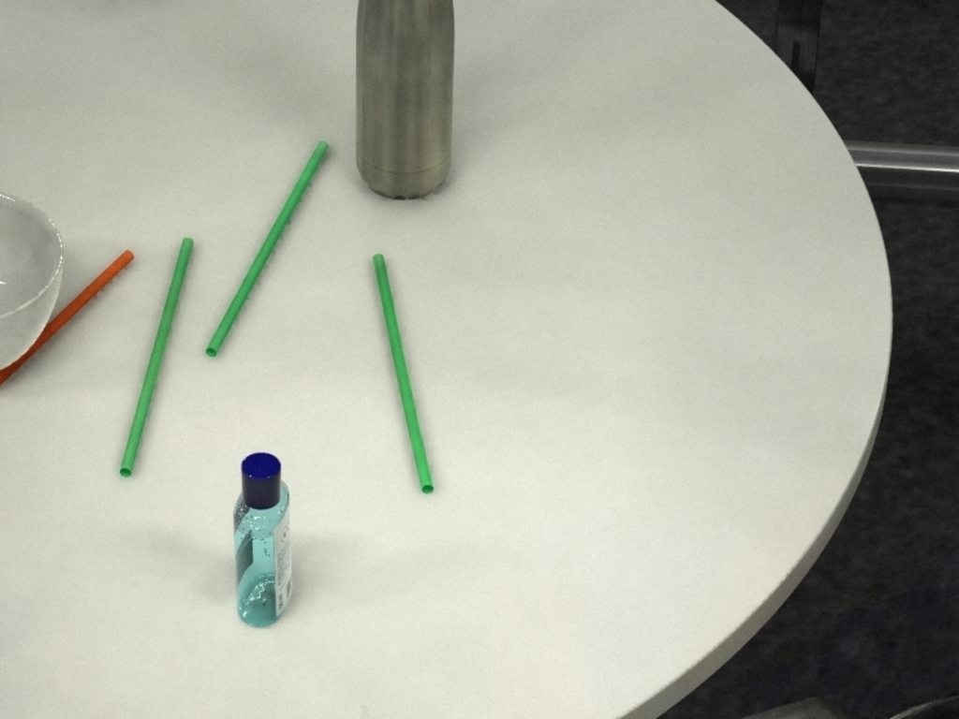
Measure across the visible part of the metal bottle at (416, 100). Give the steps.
True span ≈ 6.9 cm
Endpoints: (355, 100), (453, 100)
Apparent span = 453 - 355 = 98 px
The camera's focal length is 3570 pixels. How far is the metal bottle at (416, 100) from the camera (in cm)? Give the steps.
Depth = focal length · true span / apparent span = 3570 · 6.9 / 98 = 251.4 cm
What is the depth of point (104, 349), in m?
2.430
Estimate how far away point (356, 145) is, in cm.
256.5
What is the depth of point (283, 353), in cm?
243.1
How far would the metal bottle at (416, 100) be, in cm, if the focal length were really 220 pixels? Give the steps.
Depth = focal length · true span / apparent span = 220 · 6.9 / 98 = 15.5 cm
